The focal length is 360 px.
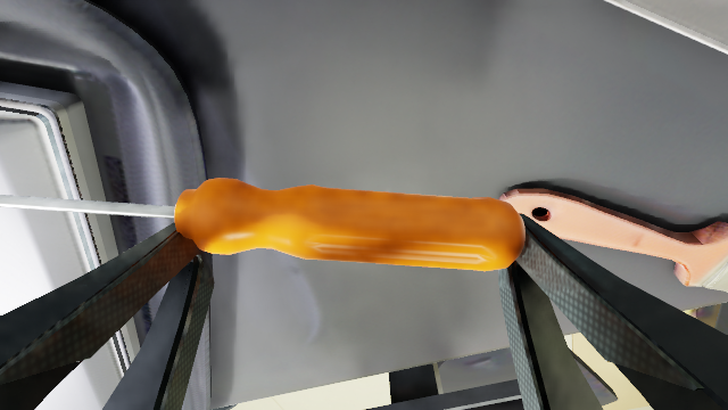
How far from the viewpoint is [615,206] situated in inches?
7.17

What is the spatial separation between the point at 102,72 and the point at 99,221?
6.5 centimetres

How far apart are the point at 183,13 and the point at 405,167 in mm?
105

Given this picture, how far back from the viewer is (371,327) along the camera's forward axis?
231 millimetres

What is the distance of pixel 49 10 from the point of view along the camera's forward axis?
117 millimetres

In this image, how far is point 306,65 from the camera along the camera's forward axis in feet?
0.464

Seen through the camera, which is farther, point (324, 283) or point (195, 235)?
point (324, 283)

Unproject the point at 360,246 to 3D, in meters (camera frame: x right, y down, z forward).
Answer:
(-0.001, 0.010, 0.088)

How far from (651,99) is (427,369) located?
268 millimetres

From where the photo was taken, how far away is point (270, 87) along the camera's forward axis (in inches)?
5.74

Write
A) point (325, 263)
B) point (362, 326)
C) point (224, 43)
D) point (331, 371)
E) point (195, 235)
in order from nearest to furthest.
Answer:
point (195, 235) → point (224, 43) → point (325, 263) → point (362, 326) → point (331, 371)

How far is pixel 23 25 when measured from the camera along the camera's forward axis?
123mm

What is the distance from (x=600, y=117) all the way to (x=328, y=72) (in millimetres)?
117

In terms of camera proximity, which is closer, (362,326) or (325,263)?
(325,263)

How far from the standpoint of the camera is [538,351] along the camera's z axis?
89 millimetres

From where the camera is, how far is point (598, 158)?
0.167 m

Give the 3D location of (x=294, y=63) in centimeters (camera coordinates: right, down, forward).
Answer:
(-2.7, -5.5, 14.1)
